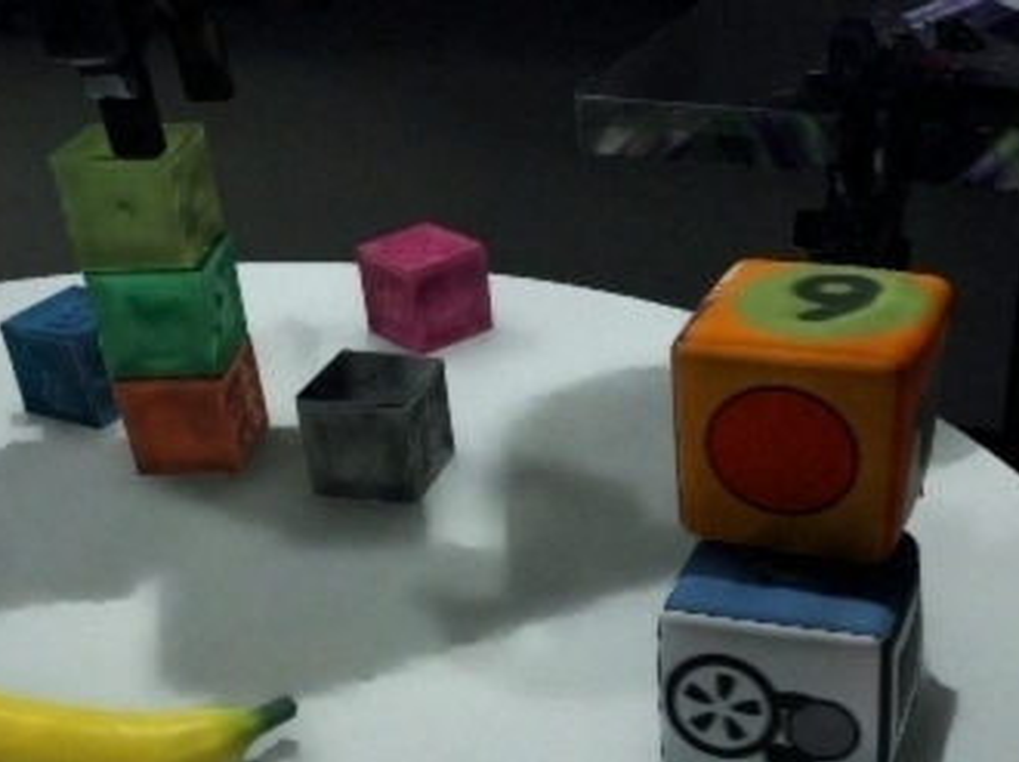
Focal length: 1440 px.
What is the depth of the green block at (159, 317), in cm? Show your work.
Actual size ≈ 7.3 cm
Endpoints: (97, 333), (240, 297)
Apparent size = √((240 − 97)² + (333 − 297)²) = 147 px
Distance from the camera = focal length × actual size / apparent size = 1440 × 7.3 / 147 = 71.5 cm
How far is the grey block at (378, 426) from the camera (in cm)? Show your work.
Actual size ≈ 7.9 cm
Endpoints: (299, 420), (453, 433)
Apparent size = √((453 − 299)² + (433 − 420)²) = 155 px
Distance from the camera = focal length × actual size / apparent size = 1440 × 7.9 / 155 = 73.4 cm
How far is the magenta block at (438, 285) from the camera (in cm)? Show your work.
Actual size ≈ 7.4 cm
Endpoints: (364, 298), (487, 278)
Apparent size = √((487 − 364)² + (298 − 278)²) = 125 px
Distance from the camera = focal length × actual size / apparent size = 1440 × 7.4 / 125 = 85.2 cm
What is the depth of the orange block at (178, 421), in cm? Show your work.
Actual size ≈ 7.4 cm
Endpoints: (126, 437), (265, 396)
Apparent size = √((265 − 126)² + (437 − 396)²) = 145 px
Distance from the camera = focal length × actual size / apparent size = 1440 × 7.4 / 145 = 73.5 cm
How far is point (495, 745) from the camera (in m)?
0.540
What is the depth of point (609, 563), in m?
0.643
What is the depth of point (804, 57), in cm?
98.8
